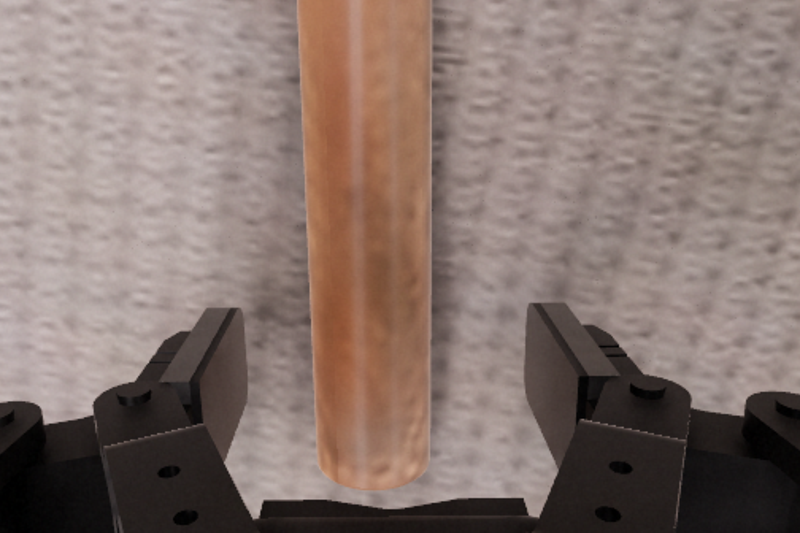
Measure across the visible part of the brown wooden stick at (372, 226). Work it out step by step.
True span ≈ 2.5 cm
Edge pixels: (306, 226), (431, 226)
Span in the image = 431 − 306 = 125 px
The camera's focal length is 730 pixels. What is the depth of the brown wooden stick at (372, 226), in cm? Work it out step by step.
Distance from the camera = focal length × true span / span in the image = 730 × 2.5 / 125 = 14.6 cm
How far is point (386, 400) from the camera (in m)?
0.150
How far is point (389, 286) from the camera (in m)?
0.144
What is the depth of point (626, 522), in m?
0.071
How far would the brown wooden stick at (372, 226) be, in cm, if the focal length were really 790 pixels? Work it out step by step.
Distance from the camera = focal length × true span / span in the image = 790 × 2.5 / 125 = 15.8 cm
